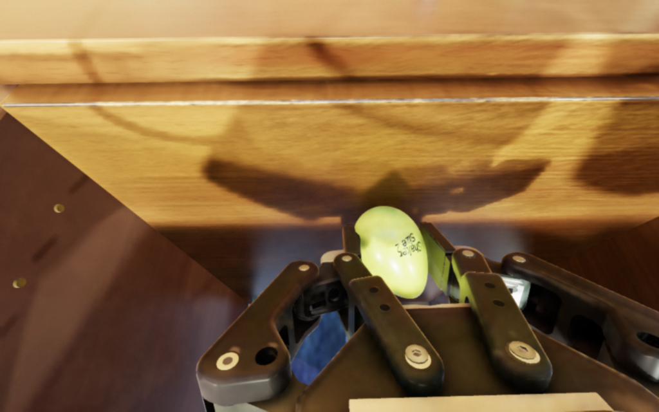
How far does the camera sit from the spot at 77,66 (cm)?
Around 10.2 cm.
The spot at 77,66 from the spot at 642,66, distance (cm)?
Looks like 20.7 cm.
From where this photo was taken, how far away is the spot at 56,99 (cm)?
I'd say 10.2 cm.
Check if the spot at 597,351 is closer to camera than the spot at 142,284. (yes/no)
yes
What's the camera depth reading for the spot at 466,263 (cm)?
About 11.4 cm from the camera.
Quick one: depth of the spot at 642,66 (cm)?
Estimated at 10.5 cm.
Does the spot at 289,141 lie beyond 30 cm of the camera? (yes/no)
no
